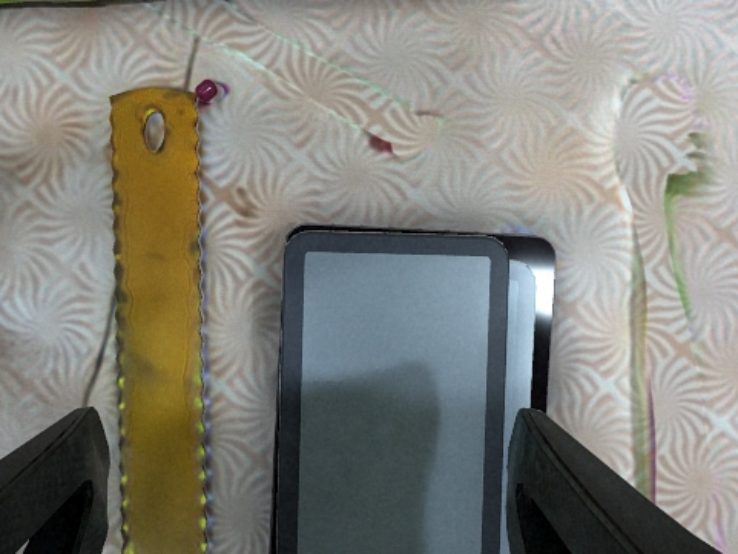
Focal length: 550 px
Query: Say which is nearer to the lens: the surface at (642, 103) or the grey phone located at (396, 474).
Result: I'd say the grey phone located at (396, 474).
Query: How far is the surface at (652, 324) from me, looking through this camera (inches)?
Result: Somewhere near 6.3 inches.
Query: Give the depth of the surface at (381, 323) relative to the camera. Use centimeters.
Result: Depth: 12.9 centimeters.
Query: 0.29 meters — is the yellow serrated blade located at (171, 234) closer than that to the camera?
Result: Yes.
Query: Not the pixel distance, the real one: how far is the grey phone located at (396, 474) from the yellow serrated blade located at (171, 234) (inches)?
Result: roughly 3.4 inches
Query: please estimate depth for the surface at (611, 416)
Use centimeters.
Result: Around 16.1 centimeters.
